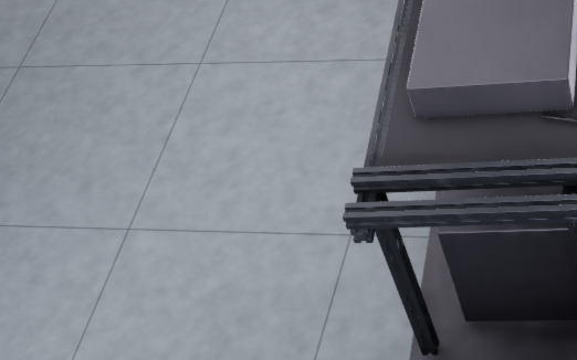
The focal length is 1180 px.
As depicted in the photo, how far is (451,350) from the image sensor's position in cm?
221.2

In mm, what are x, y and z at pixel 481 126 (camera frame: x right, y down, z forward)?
(310, -87, 1884)

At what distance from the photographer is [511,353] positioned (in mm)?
2167

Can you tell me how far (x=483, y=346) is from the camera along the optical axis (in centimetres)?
219.7

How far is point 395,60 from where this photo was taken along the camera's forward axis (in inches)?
81.26

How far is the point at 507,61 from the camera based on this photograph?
186.4 cm

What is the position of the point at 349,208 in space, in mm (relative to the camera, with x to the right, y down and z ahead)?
(95, 43, 1820)

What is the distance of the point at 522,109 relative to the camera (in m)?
1.872

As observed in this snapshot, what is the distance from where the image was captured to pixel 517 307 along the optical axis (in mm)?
2173

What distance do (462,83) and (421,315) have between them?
477 millimetres

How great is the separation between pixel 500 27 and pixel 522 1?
67 mm

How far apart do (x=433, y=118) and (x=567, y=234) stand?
0.311 m

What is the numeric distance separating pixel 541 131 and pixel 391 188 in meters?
0.252

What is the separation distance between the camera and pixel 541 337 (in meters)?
2.171
